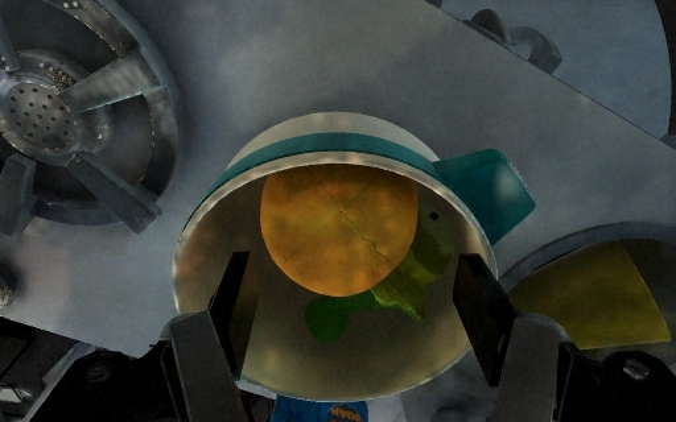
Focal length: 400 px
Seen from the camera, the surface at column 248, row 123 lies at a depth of 204 mm.
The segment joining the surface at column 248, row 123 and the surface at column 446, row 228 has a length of 112 mm.
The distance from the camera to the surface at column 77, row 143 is 196 mm.
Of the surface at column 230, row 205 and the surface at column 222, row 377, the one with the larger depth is the surface at column 230, row 205.
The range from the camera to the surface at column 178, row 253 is 139 mm.
